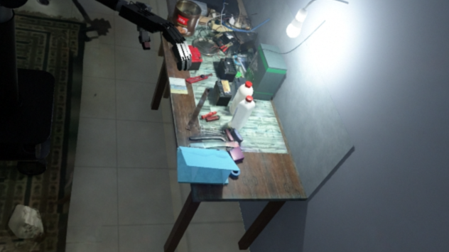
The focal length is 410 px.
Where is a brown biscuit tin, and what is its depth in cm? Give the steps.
Location: (187, 24)
Edges: (173, 14), (198, 22)
Span in the image = √((198 − 173)² + (22 − 14)²) = 26 px
True span ≈ 15.3 cm
Depth = focal length × true span ÷ span in the image = 410 × 15.3 ÷ 26 = 241.3 cm
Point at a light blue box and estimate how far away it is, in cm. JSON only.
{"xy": [187, 164], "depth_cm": 168.4}
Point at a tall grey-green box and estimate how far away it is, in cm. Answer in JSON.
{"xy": [262, 87], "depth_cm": 225.4}
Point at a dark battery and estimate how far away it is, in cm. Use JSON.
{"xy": [227, 74], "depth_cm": 228.1}
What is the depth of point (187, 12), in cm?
250.6
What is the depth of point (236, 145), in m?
2.028
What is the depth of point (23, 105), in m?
2.161
